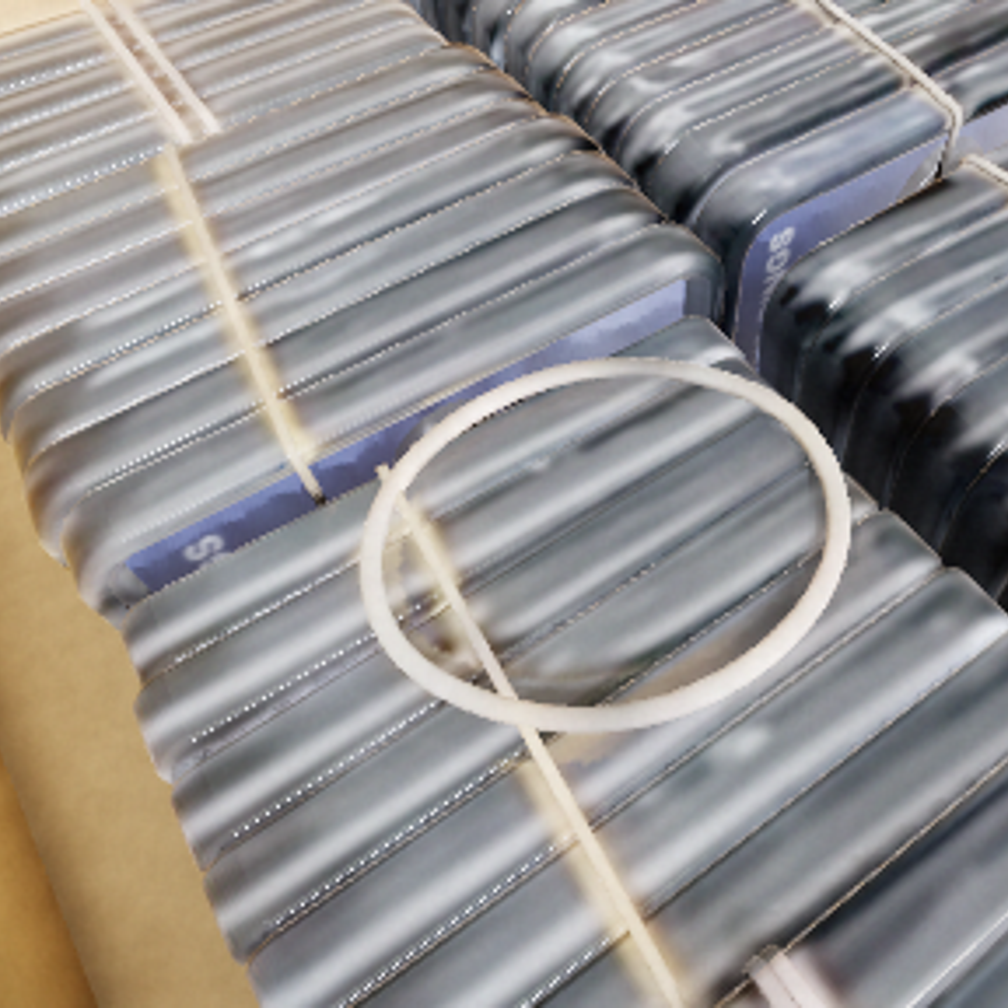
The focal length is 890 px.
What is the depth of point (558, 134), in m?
0.124
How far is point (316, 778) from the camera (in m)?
0.085
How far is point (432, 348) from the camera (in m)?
0.106
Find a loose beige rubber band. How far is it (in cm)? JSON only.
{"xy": [617, 369], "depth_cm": 10.8}
